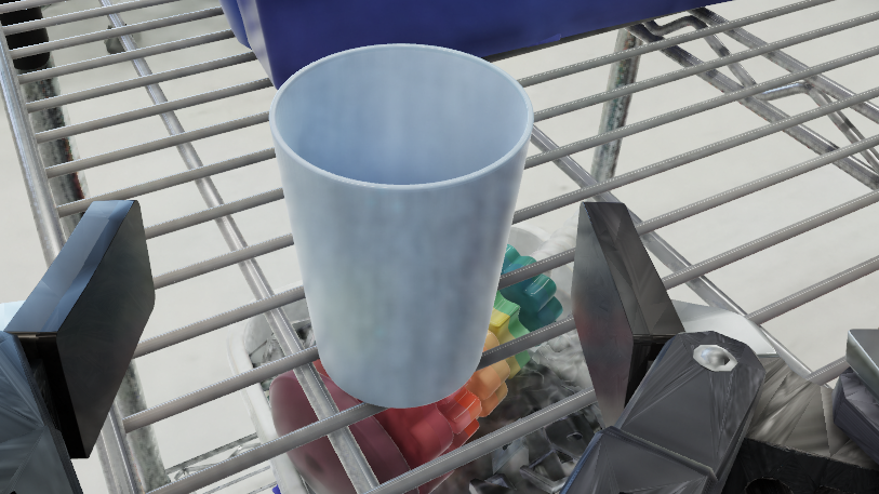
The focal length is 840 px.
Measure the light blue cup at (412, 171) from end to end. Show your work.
Actual size ≈ 7.6 cm
Opposite edges: (386, 44), (457, 390)
Size in the image = √((457 − 386)² + (390 − 44)²) = 353 px
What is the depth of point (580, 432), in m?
0.717
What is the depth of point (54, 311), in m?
0.111
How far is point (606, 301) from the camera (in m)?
0.121
